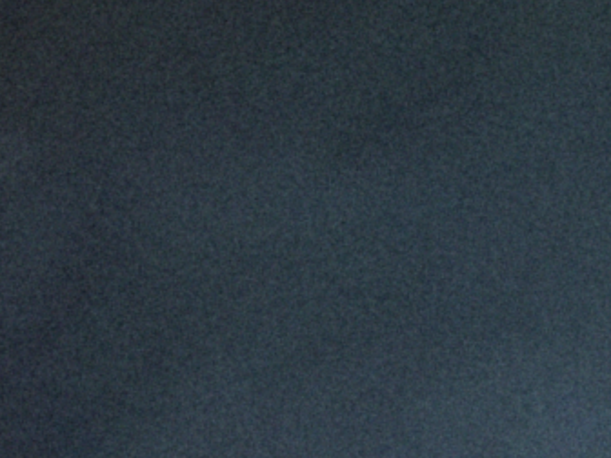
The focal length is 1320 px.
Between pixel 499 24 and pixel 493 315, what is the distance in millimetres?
44

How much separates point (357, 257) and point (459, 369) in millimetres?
25

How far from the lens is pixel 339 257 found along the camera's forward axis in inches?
7.69

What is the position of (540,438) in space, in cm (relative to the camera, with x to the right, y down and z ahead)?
(3.0, 2.7, 16.8)

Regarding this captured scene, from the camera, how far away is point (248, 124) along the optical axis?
0.213 m

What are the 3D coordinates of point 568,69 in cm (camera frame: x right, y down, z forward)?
(3.6, -2.2, 18.3)

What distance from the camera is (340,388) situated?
188 millimetres

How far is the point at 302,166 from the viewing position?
204 mm

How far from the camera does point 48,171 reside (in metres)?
0.237

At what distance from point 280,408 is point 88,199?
0.059m

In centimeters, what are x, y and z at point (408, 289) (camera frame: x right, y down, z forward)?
(1.4, 0.9, 18.7)

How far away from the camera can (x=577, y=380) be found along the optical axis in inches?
6.63

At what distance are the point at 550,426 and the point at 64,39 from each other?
0.124 m

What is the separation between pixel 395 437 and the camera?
18.0cm

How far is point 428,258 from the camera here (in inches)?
7.35

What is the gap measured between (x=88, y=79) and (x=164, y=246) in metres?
0.041

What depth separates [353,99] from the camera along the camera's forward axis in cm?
20.2
